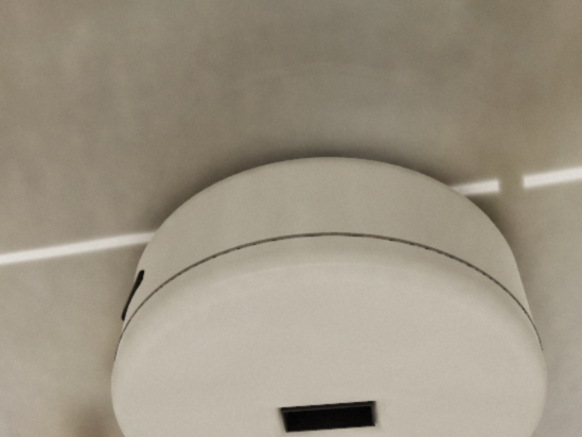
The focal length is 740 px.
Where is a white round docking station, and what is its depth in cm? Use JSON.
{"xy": [257, 387], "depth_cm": 9.7}
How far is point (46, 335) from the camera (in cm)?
12.5
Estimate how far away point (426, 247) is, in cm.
8.6
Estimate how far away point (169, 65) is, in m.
0.090
